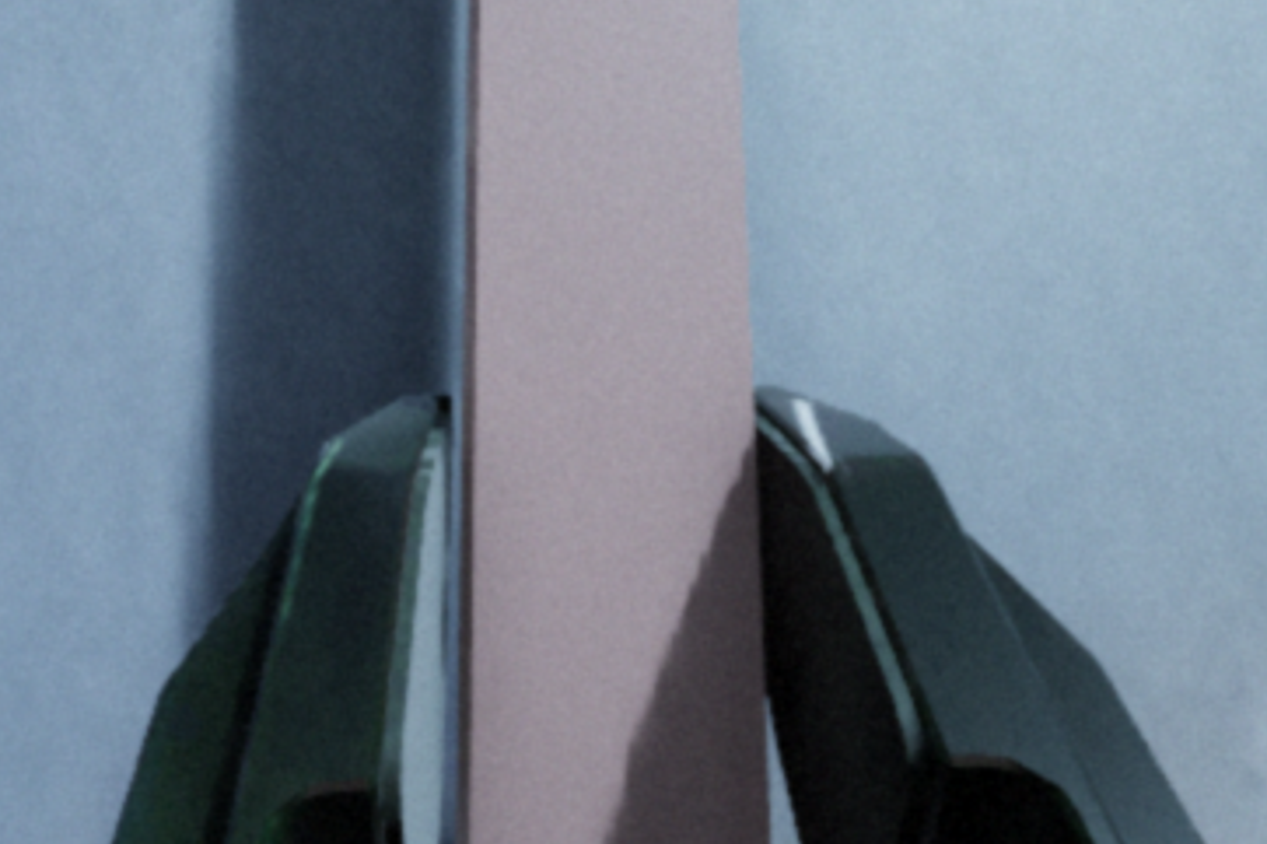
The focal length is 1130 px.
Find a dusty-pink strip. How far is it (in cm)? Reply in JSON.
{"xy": [607, 754], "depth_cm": 8.8}
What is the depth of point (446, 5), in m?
0.162
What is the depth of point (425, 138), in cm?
15.6
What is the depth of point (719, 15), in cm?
10.5
